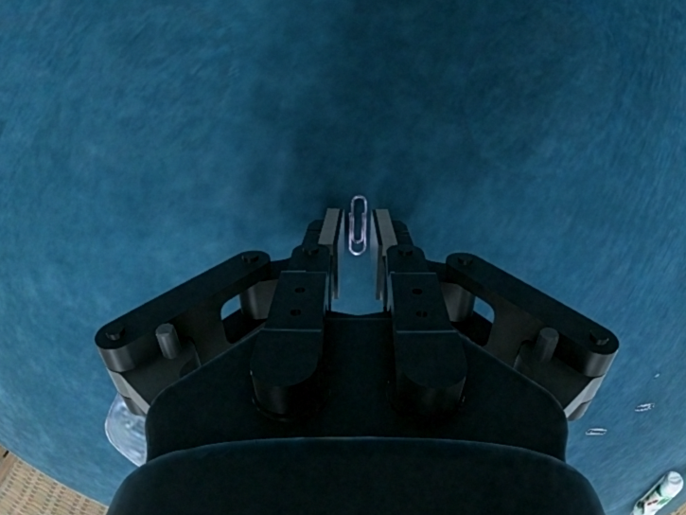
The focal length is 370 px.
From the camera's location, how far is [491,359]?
2.92 inches

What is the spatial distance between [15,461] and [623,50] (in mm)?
1159

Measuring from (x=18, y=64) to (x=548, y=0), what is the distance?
271 millimetres

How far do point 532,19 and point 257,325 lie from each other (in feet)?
0.53

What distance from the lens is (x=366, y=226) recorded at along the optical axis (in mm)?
168

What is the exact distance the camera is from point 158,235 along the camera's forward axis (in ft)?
0.57

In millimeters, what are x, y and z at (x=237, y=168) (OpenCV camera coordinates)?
(-47, -39, 157)

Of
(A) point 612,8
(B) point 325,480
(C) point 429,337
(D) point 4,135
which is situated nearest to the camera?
(B) point 325,480

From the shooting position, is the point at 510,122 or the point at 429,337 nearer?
the point at 429,337

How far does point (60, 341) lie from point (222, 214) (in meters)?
0.19

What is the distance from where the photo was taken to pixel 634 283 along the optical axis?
18.0cm

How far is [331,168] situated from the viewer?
15.6 cm

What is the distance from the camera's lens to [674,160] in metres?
0.14

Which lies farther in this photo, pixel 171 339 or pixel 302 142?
pixel 302 142

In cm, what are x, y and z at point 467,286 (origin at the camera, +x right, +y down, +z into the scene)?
(3.6, 0.9, 10.4)

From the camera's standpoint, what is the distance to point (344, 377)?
0.235 ft

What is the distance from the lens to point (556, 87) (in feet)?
0.44

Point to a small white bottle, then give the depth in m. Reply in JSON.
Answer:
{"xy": [649, 506], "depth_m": 0.330}
